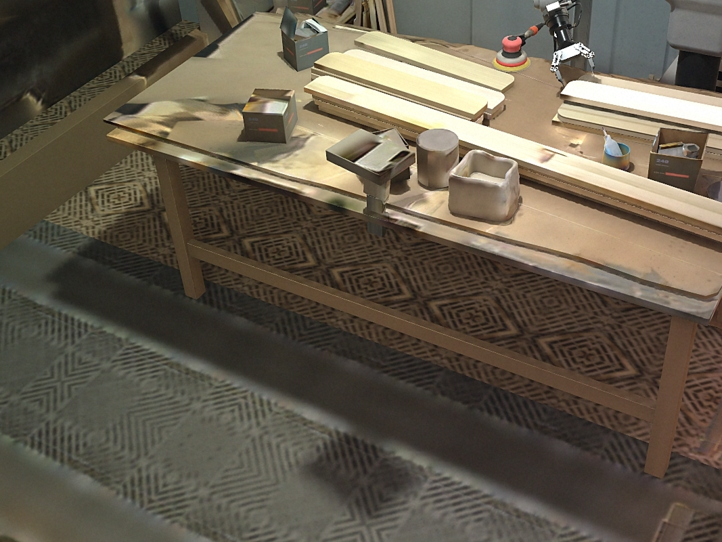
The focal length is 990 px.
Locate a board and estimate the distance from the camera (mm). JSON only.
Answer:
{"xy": [405, 89], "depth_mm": 3027}

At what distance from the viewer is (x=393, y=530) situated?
9.123ft

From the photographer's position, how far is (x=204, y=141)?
3.018 meters

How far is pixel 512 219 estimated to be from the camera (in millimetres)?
2616

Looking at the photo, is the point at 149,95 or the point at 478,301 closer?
the point at 149,95

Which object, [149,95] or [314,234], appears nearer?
[149,95]

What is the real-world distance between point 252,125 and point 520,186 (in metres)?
0.824

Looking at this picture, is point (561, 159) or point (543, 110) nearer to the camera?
point (561, 159)

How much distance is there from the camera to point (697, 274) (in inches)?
94.58

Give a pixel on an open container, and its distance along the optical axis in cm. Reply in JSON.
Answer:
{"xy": [486, 193], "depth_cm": 257.4}

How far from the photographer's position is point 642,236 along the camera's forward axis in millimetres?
2528

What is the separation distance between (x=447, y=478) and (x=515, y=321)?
71.0 centimetres

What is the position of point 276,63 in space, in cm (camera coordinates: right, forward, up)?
(-28.9, 338.0, 70.9)

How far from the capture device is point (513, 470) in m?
2.916

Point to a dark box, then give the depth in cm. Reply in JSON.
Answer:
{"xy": [273, 117], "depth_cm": 292.5}

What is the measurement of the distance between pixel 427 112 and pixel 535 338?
895mm

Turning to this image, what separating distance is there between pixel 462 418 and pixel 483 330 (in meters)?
0.400

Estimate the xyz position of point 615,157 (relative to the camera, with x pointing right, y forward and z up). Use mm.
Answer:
(695, 2720, 310)

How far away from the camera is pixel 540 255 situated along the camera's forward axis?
2519mm

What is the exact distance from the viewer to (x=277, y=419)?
3.129 meters
